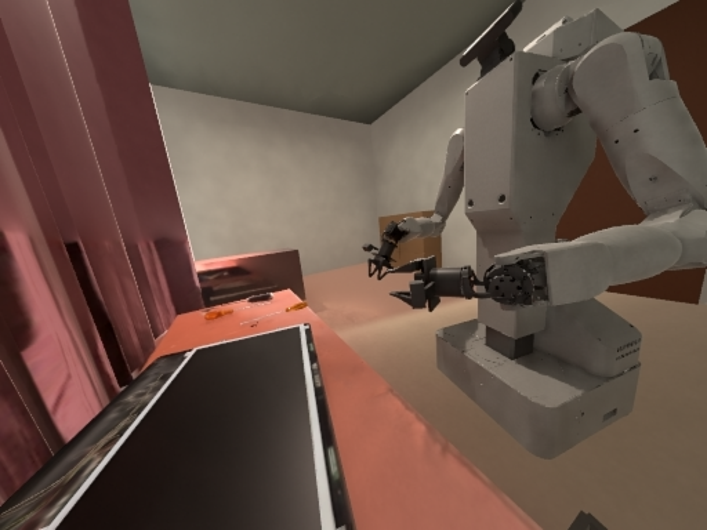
Tell me the distance from the viewpoint to the spot at (160, 454). In centimeters, please. Round it. Return JSON.
Answer: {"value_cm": 26}
The spot at (649, 130) — depth, in centimeters? Round it. Return JSON.
Answer: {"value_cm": 43}
Distance of the spot at (555, 290) from the lens, in centimeters? Round it. Return JSON.
Answer: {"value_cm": 32}
Tell me the distance between the camera and the spot at (576, 37). In centimeters, please. Round it. Return JSON.
Answer: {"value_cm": 58}
Compute the depth of the spot at (483, 256) in camera coordinates. In centimeters, please. Round it. Return JSON.
Answer: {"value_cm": 82}
